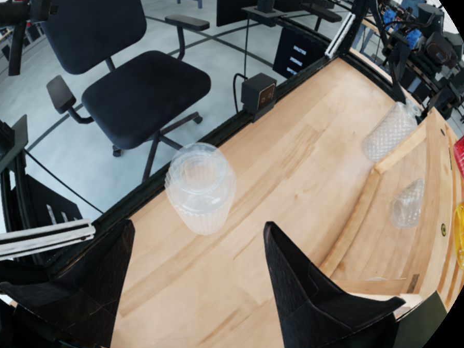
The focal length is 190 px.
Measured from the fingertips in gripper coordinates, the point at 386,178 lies 33.7 centimeters to the right, 7.1 centimeters down and 13.9 centimeters forward.
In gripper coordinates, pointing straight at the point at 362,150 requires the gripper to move down.
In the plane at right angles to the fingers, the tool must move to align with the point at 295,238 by 11.7 centimeters to the right and 11.2 centimeters down.
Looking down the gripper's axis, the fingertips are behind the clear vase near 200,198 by 2.9 centimeters.
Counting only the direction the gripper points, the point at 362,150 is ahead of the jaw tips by 19.1 centimeters.
